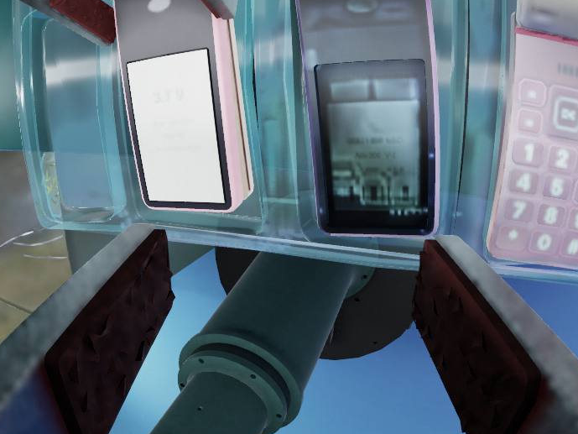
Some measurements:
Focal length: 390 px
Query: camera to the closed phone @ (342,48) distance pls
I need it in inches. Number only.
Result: 5.5
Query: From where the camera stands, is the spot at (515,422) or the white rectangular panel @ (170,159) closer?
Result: spot at (515,422)
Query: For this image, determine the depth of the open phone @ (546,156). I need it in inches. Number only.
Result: 5.3
